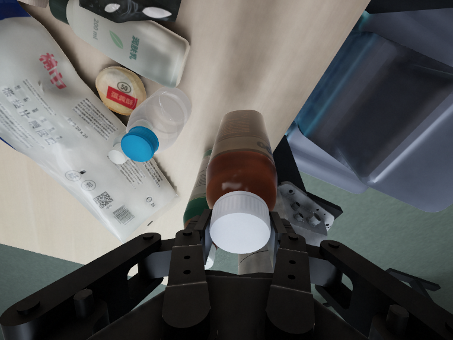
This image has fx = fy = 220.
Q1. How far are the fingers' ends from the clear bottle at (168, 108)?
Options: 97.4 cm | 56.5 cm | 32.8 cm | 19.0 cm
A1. 19.0 cm

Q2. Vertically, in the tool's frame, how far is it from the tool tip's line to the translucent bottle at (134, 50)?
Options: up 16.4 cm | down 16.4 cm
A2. up 16.4 cm

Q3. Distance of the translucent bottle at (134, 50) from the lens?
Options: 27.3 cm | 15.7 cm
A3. 27.3 cm

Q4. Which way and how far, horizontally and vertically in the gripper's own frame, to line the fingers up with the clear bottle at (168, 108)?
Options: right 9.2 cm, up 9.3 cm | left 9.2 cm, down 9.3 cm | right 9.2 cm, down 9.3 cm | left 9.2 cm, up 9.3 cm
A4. left 9.2 cm, up 9.3 cm

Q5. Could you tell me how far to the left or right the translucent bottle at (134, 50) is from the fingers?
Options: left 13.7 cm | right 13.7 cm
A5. left 13.7 cm

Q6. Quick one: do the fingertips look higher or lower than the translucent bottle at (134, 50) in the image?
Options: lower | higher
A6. lower

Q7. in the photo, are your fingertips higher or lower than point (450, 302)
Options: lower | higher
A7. higher

